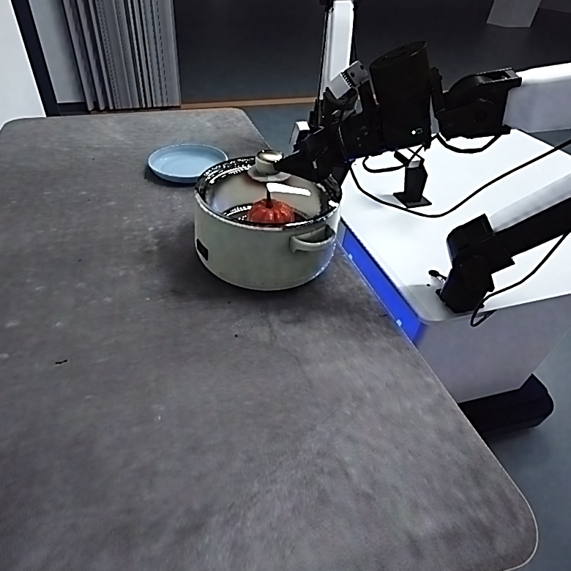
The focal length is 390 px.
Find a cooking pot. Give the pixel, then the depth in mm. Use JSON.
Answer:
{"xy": [263, 260], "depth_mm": 579}

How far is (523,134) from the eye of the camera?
1.238 meters

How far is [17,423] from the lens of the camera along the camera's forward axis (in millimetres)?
430

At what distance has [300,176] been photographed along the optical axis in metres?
0.543

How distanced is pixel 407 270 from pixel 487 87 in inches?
13.14

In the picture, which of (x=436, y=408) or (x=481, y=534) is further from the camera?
(x=436, y=408)

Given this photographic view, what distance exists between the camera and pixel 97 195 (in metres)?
0.839

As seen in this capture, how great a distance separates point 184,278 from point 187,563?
0.413 m

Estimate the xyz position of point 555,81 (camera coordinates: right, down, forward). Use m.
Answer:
(0.277, -0.213, 0.438)

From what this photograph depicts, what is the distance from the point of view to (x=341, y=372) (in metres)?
0.540

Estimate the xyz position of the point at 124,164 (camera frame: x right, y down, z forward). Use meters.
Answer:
(-0.426, -0.316, 0.965)

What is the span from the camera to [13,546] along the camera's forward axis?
343 mm

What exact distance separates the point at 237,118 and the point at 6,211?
0.784 meters

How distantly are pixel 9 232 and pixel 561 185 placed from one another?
0.905 metres

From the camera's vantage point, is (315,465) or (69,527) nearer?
(69,527)

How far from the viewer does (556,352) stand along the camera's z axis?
166.8 centimetres

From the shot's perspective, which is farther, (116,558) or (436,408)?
(436,408)

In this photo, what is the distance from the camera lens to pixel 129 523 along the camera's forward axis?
371 millimetres

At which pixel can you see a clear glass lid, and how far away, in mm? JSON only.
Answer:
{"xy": [227, 192], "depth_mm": 577}
